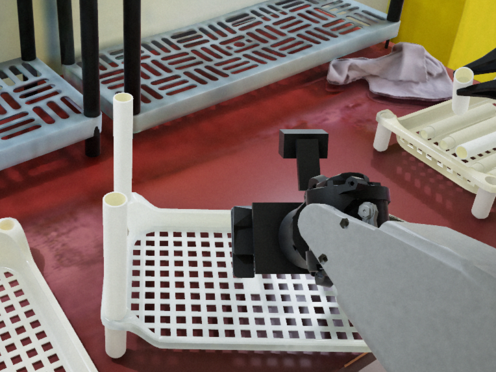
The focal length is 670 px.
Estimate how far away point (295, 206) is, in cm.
62.3
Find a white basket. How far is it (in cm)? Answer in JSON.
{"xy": [182, 220], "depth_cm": 75.3}
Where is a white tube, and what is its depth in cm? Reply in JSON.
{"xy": [467, 74], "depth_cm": 75.0}
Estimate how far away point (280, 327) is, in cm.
63.6
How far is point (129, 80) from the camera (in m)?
0.876
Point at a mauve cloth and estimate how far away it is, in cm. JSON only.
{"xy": [430, 81], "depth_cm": 107.0}
